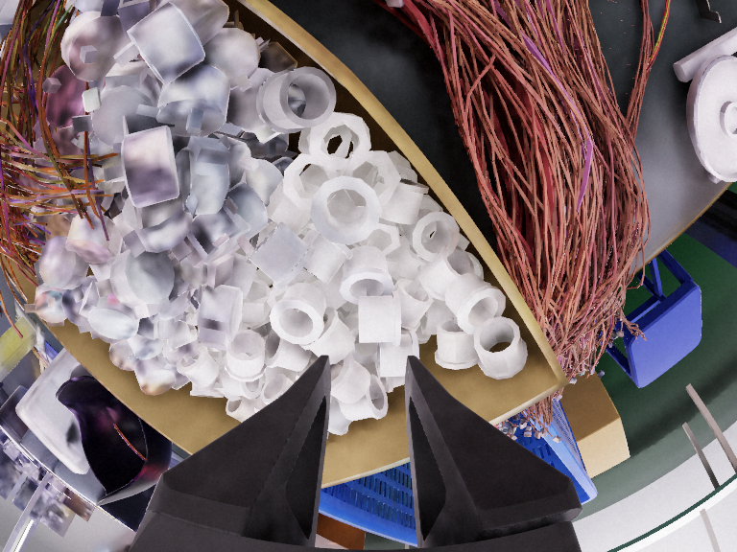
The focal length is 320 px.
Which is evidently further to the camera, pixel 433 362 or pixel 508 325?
pixel 433 362

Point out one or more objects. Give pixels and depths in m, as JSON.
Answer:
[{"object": "white flanged connector", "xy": [387, 313], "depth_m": 0.130}]

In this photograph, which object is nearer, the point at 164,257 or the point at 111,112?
the point at 111,112

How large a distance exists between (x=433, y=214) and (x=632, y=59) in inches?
6.97

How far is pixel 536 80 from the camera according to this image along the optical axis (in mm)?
96

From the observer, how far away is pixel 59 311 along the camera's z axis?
12.1cm

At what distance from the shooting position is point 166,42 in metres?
0.06

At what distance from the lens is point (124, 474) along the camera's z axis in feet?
0.60

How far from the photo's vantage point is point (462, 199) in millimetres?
179

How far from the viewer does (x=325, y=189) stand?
0.10 meters

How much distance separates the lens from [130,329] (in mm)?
111

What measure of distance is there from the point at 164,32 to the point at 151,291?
0.09 meters

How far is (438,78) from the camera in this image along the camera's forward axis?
0.484ft

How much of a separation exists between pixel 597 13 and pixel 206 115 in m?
0.22

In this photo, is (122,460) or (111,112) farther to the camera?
(122,460)

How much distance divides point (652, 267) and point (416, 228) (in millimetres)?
1176

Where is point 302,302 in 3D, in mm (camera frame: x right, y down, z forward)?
(-26, 11, 127)

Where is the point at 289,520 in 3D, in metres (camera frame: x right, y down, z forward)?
(-0.017, 0.053, 0.054)
